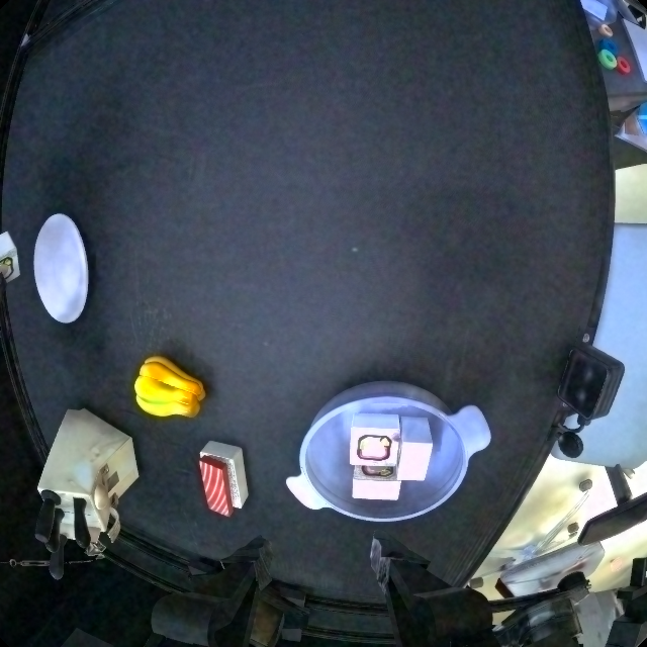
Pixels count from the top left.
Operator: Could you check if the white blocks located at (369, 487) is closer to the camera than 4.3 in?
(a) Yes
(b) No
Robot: b
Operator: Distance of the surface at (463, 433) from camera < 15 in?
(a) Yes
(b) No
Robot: a
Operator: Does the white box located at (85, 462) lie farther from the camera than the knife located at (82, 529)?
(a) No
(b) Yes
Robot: b
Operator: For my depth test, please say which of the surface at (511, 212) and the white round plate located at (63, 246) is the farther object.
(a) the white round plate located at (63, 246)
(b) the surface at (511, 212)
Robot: a
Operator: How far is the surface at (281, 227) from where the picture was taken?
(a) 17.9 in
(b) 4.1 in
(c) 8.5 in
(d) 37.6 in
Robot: c
